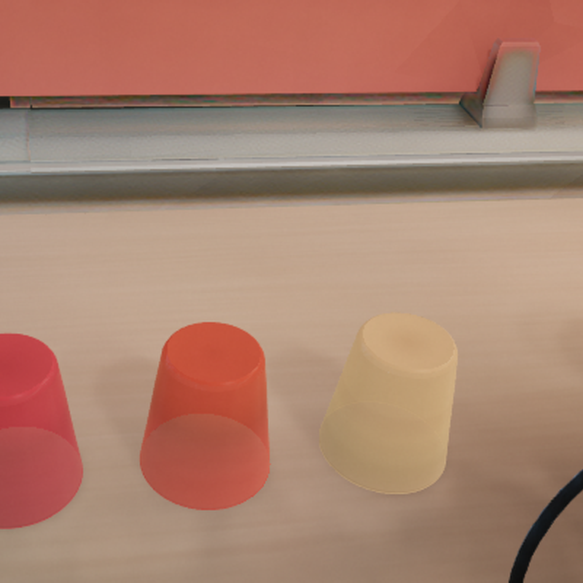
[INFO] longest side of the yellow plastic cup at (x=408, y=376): 10.4 cm.
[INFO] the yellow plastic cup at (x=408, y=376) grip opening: 6.7 cm.
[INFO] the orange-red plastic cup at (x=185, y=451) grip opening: 6.6 cm.
